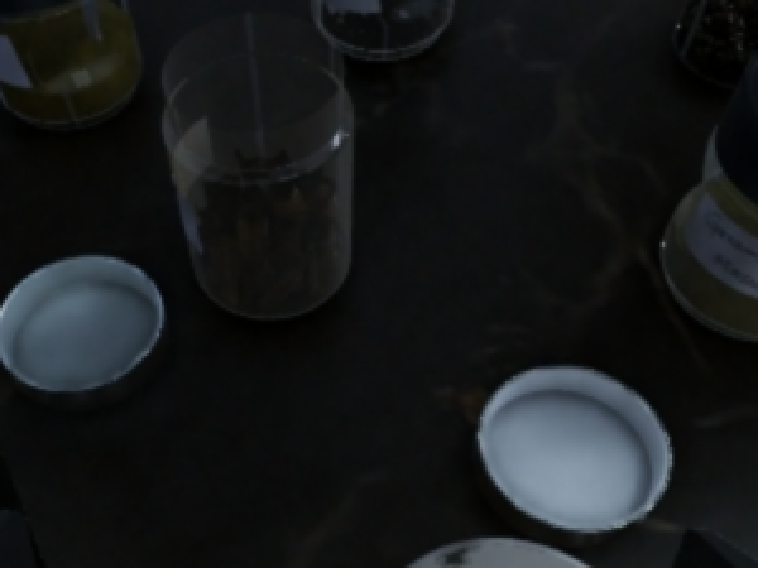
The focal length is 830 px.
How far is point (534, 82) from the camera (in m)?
0.479
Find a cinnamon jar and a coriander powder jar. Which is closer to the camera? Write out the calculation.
Cinnamon jar: at (266, 243), depth: about 35.1 cm
Coriander powder jar: at (77, 56), depth: about 43.6 cm
Depths: 35.1 < 43.6
Closer to the camera: cinnamon jar
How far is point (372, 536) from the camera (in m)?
0.341
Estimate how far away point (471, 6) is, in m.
0.517
